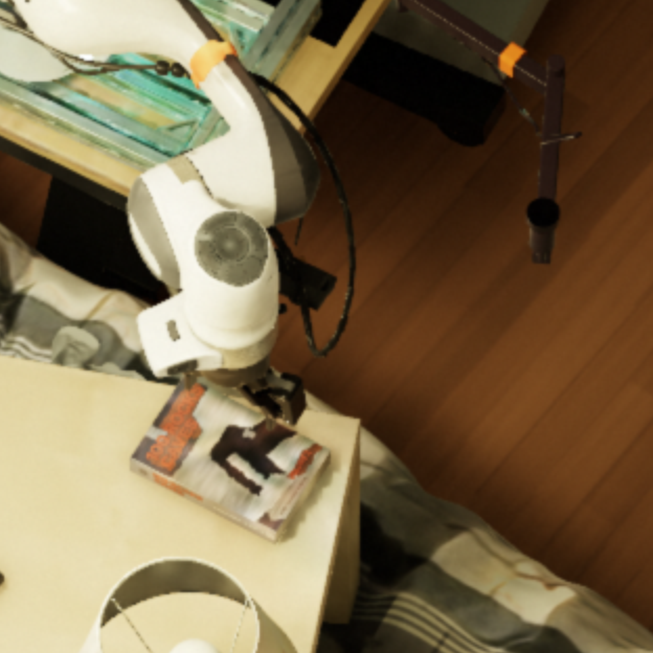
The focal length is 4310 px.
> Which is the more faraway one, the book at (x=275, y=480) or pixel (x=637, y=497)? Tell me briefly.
That would be pixel (x=637, y=497).
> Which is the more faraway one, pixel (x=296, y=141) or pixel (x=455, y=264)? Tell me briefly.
That would be pixel (x=455, y=264).
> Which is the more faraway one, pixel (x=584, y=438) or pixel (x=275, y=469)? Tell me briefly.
That would be pixel (x=584, y=438).
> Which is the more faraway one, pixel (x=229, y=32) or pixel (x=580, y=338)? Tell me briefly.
That would be pixel (x=580, y=338).
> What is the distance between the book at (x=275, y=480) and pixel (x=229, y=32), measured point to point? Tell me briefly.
I get 2.3 ft.
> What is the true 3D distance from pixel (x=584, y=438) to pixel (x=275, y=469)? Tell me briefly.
roughly 4.2 ft
